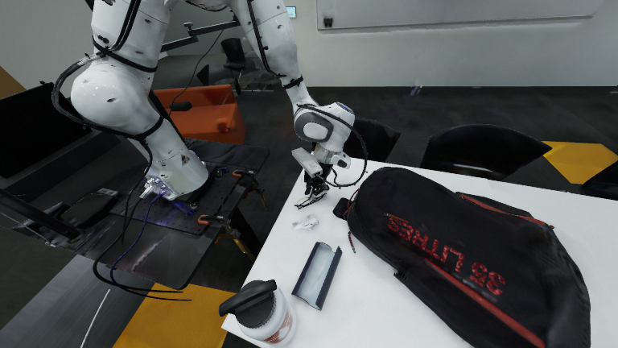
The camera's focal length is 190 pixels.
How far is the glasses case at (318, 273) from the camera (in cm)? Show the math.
Real span: about 9.0 cm
Edges: (303, 268), (333, 279)
Span in pixels = sqrt((333 - 303)^2 + (279 - 268)^2) = 32 px
Depth = focal length * real span / span in pixels = 190 * 9.0 / 32 = 53.4 cm
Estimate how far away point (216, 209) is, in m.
0.66
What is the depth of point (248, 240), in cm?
96.4
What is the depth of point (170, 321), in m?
1.12
